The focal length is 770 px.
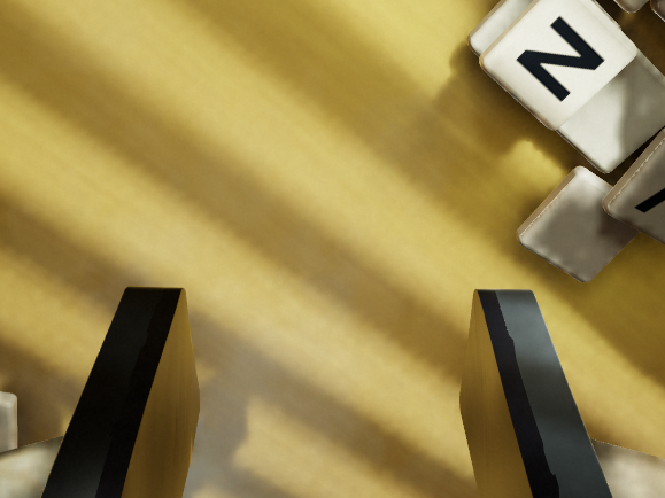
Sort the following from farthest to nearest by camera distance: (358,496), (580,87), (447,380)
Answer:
(358,496) → (447,380) → (580,87)

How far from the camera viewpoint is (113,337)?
8.8 centimetres

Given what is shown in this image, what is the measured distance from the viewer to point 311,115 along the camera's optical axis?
0.139 metres

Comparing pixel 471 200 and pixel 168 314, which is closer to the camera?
pixel 168 314

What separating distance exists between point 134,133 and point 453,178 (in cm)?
6.0

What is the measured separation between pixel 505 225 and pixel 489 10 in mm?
42

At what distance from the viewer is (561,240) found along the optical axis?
0.489 feet

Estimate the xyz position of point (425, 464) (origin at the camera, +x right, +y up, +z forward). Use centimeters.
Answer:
(2.3, -5.3, 18.8)

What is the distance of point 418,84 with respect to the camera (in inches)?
5.37

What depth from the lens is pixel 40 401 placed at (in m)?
0.175

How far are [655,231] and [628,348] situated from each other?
0.120 ft

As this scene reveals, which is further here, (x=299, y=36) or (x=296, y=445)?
(x=296, y=445)

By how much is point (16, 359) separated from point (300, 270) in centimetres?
6.7

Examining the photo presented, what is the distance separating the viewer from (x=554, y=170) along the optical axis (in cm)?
14.6

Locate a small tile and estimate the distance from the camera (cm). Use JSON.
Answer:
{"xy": [582, 246], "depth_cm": 15.0}

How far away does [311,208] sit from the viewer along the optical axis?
14.9 centimetres

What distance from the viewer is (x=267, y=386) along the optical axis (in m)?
0.174

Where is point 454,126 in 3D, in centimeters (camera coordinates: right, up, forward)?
(2.2, 2.2, 14.1)
